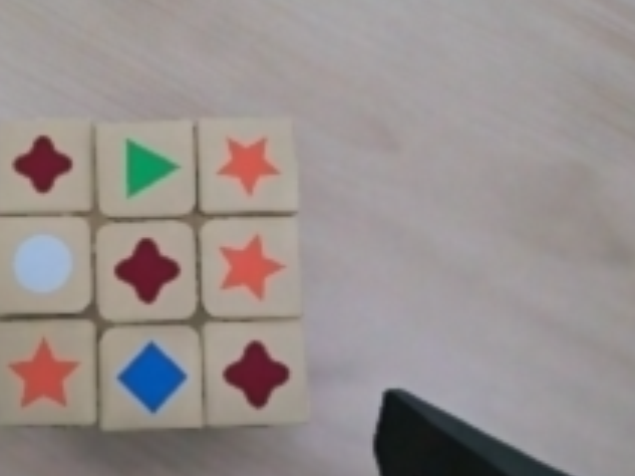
farther from lens, the wooden puzzle cube at (130,257) or the surface at (371,344): surface at (371,344)
farther from lens, the surface at (395,254) or the surface at (170,140): surface at (395,254)
farther from lens, the surface at (73,239) or the surface at (176,73): surface at (176,73)
farther from lens, the surface at (404,468) or the surface at (407,128): surface at (407,128)
point-to-point distance the surface at (395,254)–the wooden puzzle cube at (130,257) (cm): 9.2
